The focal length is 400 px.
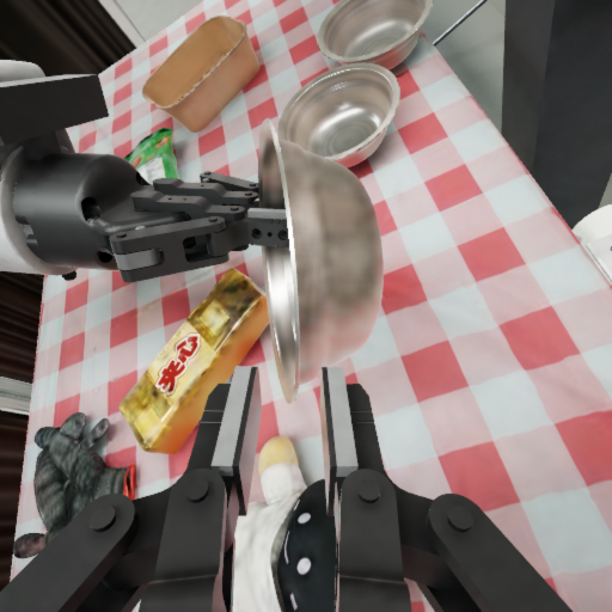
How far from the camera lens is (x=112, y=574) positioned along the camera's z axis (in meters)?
0.085

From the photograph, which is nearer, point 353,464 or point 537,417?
point 353,464

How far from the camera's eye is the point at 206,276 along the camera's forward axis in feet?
1.504

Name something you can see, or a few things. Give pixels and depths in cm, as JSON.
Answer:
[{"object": "brown paper box", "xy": [216, 44], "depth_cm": 61.4}, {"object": "gold snack package", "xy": [197, 367], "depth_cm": 35.7}, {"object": "steel bowl", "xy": [308, 287], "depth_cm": 14.4}]

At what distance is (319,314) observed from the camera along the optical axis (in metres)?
0.150

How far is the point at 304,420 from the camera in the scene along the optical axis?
34.5 cm

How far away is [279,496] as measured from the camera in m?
0.289

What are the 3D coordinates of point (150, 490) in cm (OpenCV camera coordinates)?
(-14.6, 17.3, 37.6)

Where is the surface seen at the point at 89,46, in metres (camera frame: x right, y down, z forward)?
(-0.422, -0.505, 0.782)

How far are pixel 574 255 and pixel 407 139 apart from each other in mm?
203

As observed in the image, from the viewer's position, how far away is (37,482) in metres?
0.397

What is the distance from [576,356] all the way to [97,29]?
0.958 metres

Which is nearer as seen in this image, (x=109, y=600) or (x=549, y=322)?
(x=109, y=600)

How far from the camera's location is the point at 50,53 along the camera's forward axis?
0.753 metres

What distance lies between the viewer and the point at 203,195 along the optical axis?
0.256 m

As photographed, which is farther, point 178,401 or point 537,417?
point 178,401

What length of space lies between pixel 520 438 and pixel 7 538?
2.051 feet

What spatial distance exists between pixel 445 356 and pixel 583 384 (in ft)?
0.304
